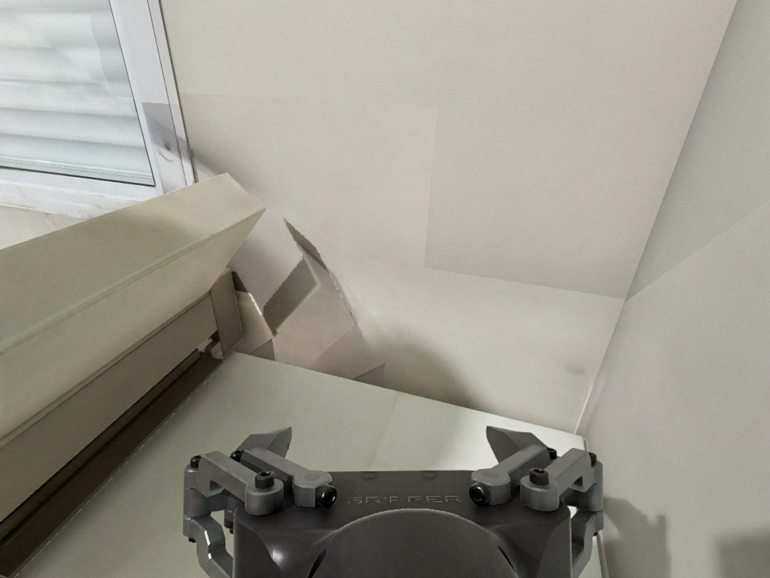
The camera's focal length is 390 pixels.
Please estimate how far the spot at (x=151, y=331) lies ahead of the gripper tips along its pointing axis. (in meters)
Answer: roughly 0.228 m
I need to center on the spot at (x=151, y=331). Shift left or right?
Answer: left
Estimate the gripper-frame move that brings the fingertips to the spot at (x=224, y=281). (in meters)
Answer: 0.220 m left, 0.103 m up and 0.339 m forward
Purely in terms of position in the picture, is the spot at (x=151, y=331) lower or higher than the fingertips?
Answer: higher
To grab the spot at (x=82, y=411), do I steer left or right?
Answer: left
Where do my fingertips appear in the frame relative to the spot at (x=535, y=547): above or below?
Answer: above
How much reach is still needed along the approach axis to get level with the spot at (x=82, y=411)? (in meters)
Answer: roughly 0.162 m
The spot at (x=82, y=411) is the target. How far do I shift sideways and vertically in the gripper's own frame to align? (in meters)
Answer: 0.286 m left and 0.032 m down
